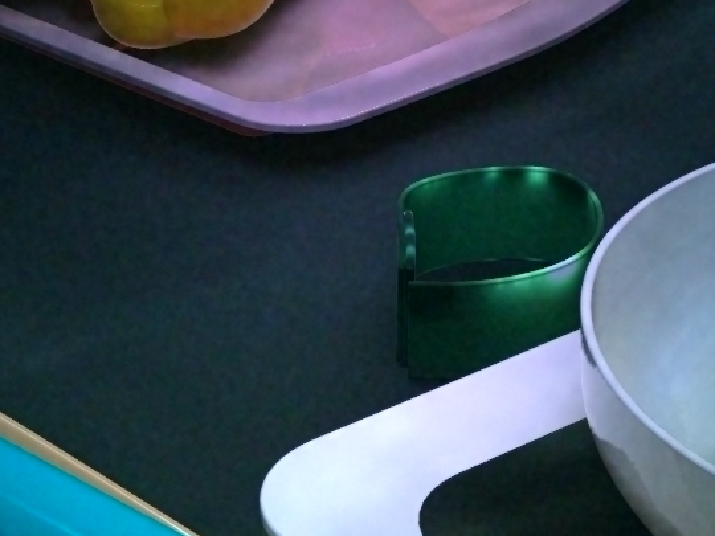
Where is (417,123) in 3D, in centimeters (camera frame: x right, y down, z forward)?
(1.2, -3.0, 58.4)

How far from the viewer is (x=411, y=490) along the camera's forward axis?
404 mm

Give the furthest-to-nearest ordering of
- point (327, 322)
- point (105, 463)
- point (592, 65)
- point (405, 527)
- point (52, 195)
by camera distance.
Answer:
point (592, 65) > point (52, 195) > point (327, 322) > point (105, 463) > point (405, 527)

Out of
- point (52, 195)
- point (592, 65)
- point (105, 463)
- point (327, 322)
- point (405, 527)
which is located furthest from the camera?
point (592, 65)

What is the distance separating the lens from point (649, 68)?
1.991 ft

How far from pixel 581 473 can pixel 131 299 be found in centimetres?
13.7

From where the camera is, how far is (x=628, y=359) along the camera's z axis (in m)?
0.409

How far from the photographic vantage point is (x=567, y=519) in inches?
15.65

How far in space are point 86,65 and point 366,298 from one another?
3.84 inches

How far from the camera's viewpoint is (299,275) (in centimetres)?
52.9

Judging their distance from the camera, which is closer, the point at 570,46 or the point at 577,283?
the point at 577,283

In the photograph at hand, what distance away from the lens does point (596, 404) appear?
37.5cm

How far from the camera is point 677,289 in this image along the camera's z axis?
16.61 inches

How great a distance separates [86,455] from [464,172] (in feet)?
0.306

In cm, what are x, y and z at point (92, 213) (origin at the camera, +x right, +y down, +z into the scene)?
(-5.2, -1.1, 55.1)

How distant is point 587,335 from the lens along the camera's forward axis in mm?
378

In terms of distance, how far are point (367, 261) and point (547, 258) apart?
34 mm

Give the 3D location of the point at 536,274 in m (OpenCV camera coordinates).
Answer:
(0.031, 0.001, 0.488)

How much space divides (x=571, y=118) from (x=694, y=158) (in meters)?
0.030

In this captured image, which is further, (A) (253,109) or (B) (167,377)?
(A) (253,109)

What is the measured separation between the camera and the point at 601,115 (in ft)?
1.925

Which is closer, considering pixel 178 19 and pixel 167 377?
pixel 167 377

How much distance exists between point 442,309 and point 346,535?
0.098 meters
